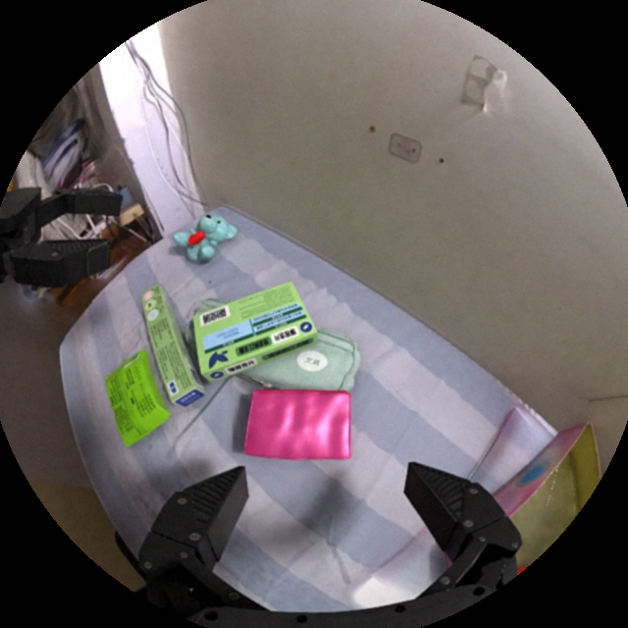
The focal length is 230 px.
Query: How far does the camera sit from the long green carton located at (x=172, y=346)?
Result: 24.2cm.
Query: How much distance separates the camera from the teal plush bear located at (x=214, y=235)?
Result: 35.1cm.
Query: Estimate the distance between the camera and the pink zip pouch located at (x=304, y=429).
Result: 18.5cm.
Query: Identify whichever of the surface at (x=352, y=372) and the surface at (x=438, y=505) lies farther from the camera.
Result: The surface at (x=352, y=372).
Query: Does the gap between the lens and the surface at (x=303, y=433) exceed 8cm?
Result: Yep.
